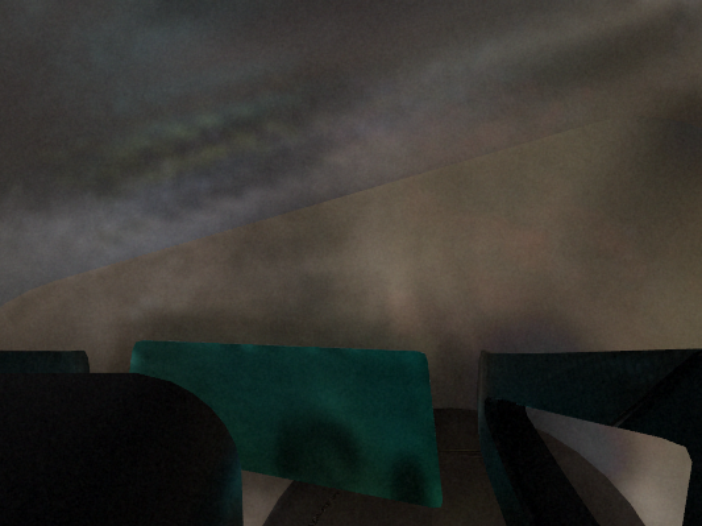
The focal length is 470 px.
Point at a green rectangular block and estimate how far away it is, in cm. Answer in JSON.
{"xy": [297, 400], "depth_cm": 10.3}
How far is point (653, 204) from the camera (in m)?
0.124
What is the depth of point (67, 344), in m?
0.116
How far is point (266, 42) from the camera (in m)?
0.101
